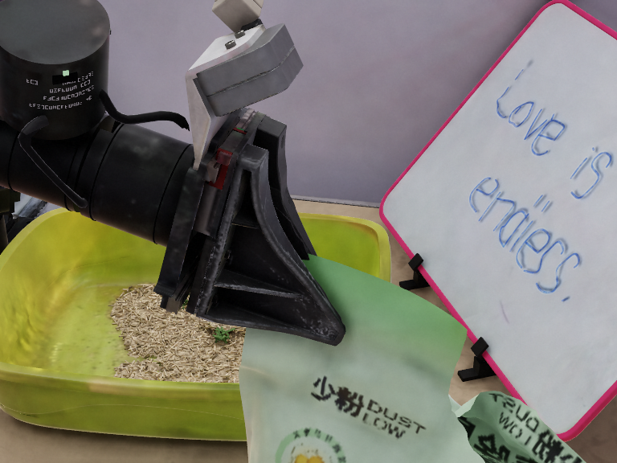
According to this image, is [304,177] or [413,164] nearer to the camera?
[413,164]

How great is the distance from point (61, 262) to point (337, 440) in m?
0.577

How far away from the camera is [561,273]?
101.0 centimetres

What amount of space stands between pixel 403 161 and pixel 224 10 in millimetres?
785

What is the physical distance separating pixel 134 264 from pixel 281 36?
66.1cm

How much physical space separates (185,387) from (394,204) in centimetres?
41.1

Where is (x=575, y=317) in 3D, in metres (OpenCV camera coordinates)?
(0.227, 0.073, 0.975)

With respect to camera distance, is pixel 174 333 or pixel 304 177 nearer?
pixel 174 333

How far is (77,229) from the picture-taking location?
1.159 m

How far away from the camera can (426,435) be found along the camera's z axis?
640 mm

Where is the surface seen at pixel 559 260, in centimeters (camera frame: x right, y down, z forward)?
(22.3, 2.5, 102.0)

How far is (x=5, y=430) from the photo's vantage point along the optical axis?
0.991 meters

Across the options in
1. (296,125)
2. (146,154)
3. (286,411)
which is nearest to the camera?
(146,154)

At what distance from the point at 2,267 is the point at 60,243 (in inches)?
4.00

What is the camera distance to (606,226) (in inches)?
39.21

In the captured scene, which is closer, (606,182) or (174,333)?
(606,182)

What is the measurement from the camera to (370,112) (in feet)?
4.336

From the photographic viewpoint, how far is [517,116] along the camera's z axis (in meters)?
1.155

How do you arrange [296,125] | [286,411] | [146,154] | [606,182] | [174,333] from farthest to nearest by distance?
[296,125] → [174,333] → [606,182] → [286,411] → [146,154]

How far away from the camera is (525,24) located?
123.4 centimetres

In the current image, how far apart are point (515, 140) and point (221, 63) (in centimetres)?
64.8

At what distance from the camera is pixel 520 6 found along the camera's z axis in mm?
1225

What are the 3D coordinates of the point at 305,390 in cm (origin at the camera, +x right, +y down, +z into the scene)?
(-0.2, 9.2, 66.2)
